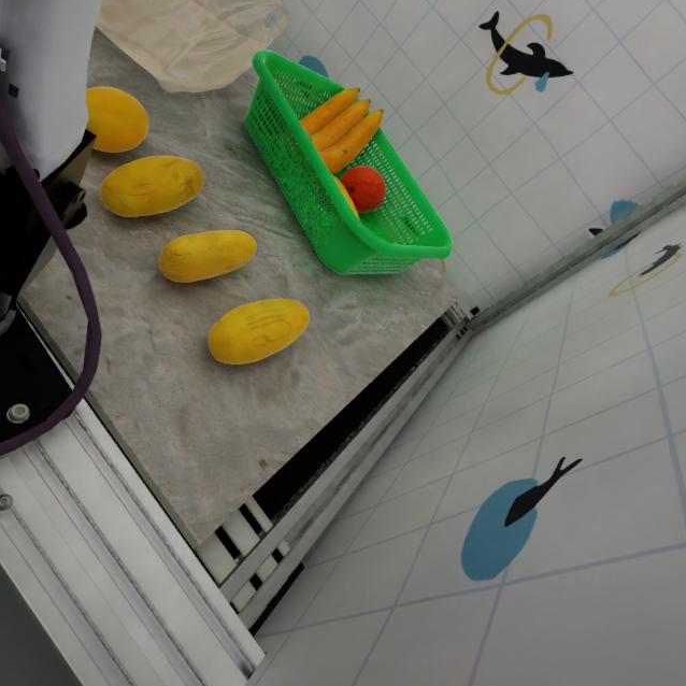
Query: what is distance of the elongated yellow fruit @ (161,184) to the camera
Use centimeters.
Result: It's roughly 42.8 centimeters from the lens.
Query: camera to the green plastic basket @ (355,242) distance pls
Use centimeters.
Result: 56.2 centimeters from the camera.
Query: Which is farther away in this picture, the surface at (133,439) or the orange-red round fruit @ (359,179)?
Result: It would be the orange-red round fruit @ (359,179).
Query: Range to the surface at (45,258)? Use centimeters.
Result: It's roughly 25.9 centimeters from the lens.
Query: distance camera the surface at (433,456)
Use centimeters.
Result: About 44.8 centimeters.
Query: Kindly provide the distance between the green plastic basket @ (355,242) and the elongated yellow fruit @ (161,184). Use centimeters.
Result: That's roughly 23.7 centimeters.
